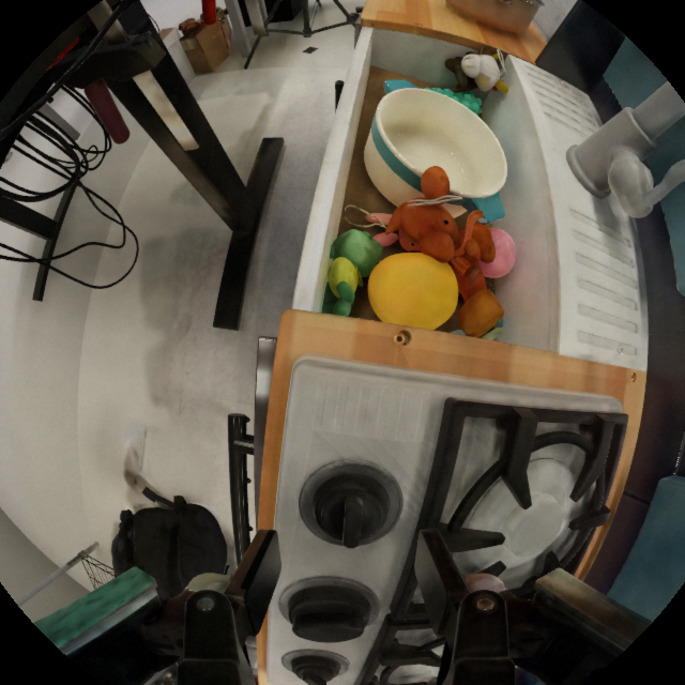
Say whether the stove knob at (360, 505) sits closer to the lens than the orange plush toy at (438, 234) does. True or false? True.
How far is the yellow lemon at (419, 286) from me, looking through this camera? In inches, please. 6.6 in.
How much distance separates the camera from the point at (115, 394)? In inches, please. 27.9 in.
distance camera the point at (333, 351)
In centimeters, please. 14.1 cm.
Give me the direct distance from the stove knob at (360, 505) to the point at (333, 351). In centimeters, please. 7.3 cm.
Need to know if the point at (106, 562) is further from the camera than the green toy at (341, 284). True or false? True.
